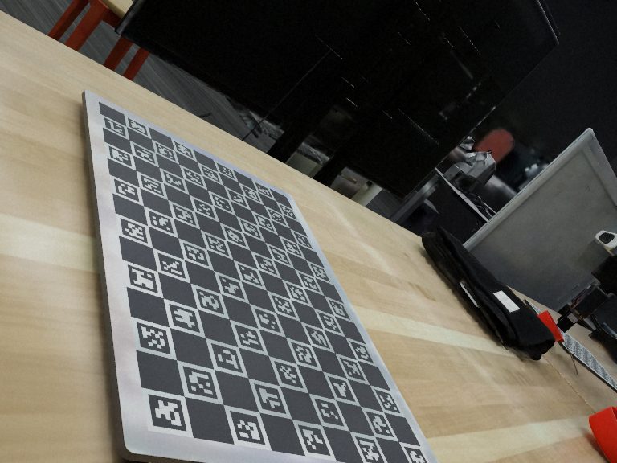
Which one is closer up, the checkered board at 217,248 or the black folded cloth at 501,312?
checkered board
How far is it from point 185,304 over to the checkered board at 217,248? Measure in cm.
7.4
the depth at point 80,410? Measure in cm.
21.7
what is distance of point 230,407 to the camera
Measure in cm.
25.9
